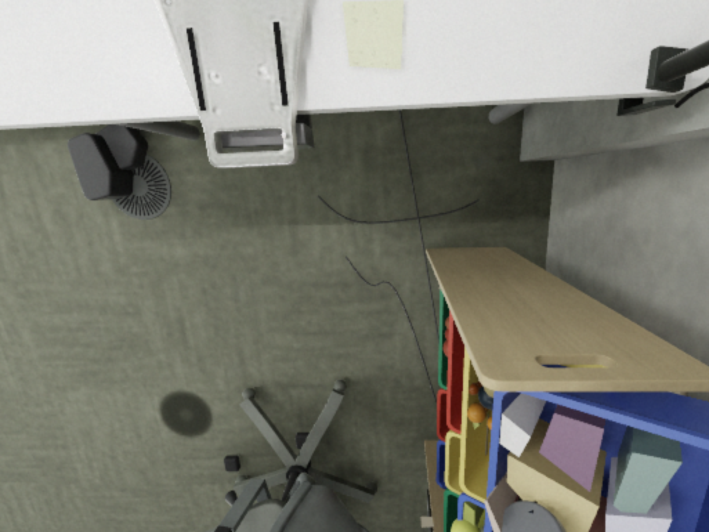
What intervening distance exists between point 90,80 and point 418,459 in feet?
5.21

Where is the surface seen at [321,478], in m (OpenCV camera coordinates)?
(-0.129, 0.862, 1.380)

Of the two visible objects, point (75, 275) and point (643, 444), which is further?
point (75, 275)

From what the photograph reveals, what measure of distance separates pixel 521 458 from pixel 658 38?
0.58 m

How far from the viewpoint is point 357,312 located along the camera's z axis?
1.35 meters

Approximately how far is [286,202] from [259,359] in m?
0.65

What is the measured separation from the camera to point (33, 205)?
140.3 cm

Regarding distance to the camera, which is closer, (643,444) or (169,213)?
(643,444)

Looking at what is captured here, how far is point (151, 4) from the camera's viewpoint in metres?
0.50

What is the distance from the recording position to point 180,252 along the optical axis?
1378mm

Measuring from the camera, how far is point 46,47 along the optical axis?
1.726 feet

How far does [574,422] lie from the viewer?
396 millimetres

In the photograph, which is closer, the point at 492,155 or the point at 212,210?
the point at 492,155

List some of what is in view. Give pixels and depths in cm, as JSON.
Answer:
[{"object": "grey metal plate", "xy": [249, 62], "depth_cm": 47.7}, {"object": "pale yellow note", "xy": [365, 18], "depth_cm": 46.5}]

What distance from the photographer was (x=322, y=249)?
1308 millimetres

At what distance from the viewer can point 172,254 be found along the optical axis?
1384 millimetres

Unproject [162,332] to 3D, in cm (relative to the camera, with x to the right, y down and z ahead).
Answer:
(-76.8, 27.3, 146.7)

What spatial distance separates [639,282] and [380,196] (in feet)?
2.60
